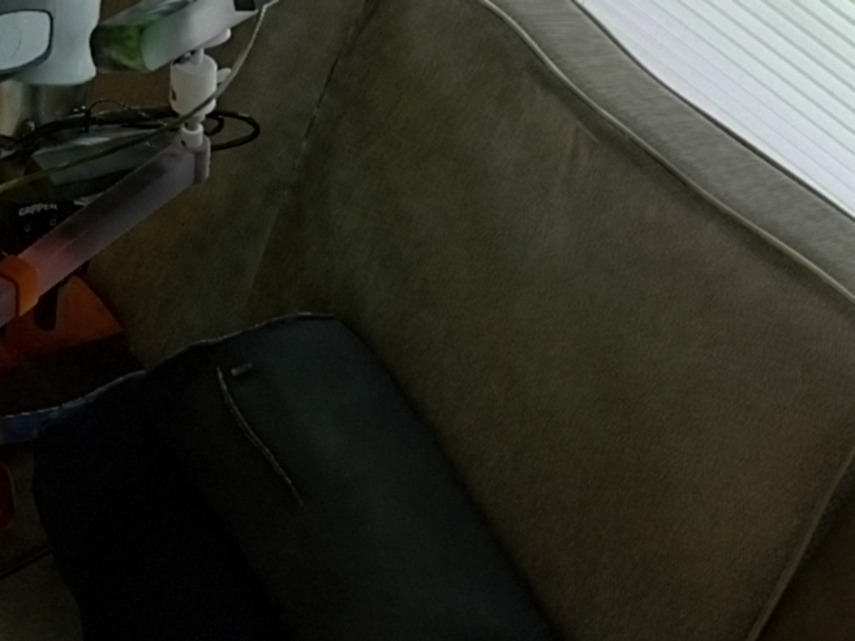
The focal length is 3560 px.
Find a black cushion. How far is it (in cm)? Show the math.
Location: (389, 584)
Opposite edges: (274, 610), (465, 492)
Size in the image = sqrt((465 - 274)^2 + (610 - 492)^2) = 225 px
Real size: about 16.7 cm
Distance = focal length * real size / size in the image = 3560 * 16.7 / 225 = 264.2 cm
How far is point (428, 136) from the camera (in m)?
2.71
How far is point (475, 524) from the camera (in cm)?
264.0
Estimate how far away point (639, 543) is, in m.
2.56
